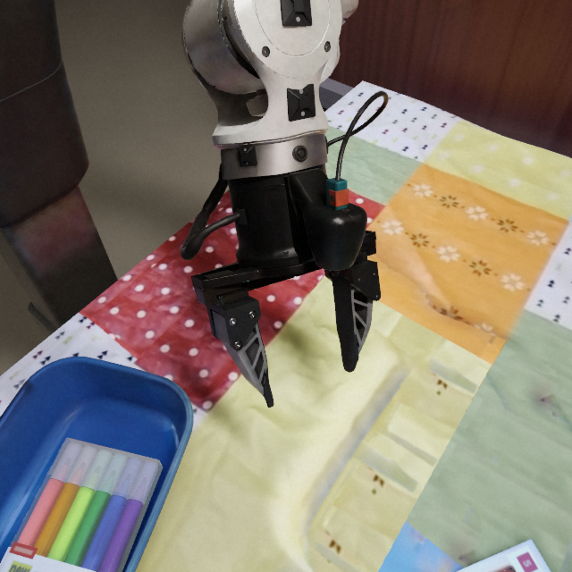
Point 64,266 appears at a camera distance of 66.4 cm.
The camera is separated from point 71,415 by 53.7 cm.
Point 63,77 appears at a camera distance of 52.2 cm.
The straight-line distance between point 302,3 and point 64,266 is 47.4 cm.
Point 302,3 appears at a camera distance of 30.9 cm.
